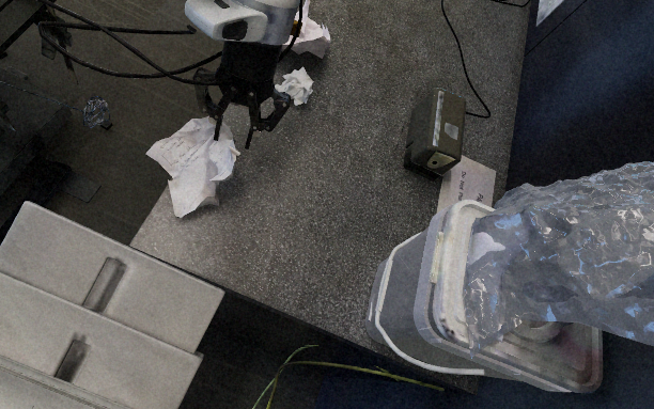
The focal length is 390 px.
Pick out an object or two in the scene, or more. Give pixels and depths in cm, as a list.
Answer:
- clear plastic bag (613, 244): 38.4 cm
- small white paper ball (301, 92): 77.5 cm

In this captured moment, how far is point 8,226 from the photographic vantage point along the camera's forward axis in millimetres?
1263

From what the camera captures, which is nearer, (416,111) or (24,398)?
(24,398)

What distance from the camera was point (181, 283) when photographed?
0.544 metres

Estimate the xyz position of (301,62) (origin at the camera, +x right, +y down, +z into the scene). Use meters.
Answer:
(-0.054, -0.306, 0.835)

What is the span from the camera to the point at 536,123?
884 millimetres

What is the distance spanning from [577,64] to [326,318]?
0.744 meters

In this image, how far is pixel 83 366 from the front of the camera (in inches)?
20.82

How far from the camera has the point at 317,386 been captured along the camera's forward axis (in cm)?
144.1

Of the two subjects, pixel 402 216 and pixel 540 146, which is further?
pixel 540 146

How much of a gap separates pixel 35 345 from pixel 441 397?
0.686 metres

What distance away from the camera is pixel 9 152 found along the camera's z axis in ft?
4.204

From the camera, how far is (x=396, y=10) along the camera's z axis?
0.995 m

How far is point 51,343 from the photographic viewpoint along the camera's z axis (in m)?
0.521

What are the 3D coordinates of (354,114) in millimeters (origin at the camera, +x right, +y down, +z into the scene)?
(57, -191, 829)

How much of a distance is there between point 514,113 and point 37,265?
102.4 cm

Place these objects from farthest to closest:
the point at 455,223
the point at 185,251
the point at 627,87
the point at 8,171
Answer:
1. the point at 8,171
2. the point at 627,87
3. the point at 185,251
4. the point at 455,223

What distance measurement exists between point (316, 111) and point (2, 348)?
0.625 m
